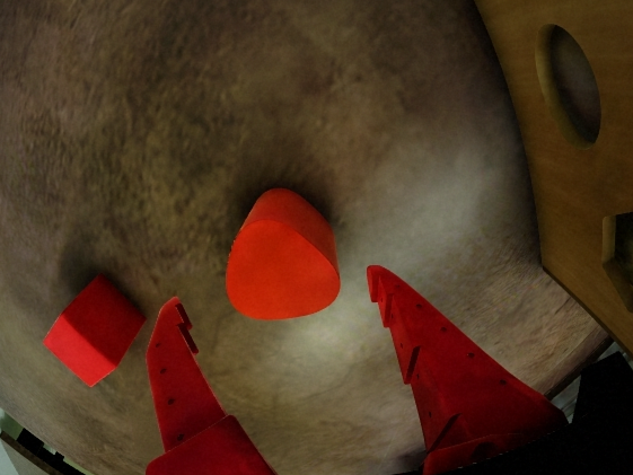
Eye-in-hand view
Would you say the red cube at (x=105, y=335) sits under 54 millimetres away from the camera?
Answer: no
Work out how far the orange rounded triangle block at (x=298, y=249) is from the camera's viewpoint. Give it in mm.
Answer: approximately 93 millimetres
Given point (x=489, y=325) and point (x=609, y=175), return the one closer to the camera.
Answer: point (x=609, y=175)
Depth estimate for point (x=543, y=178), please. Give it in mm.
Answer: approximately 106 millimetres
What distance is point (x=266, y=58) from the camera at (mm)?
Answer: approximately 101 millimetres
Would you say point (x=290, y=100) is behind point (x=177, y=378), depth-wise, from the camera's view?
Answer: yes
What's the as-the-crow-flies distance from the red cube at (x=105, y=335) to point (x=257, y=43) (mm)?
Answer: approximately 142 millimetres
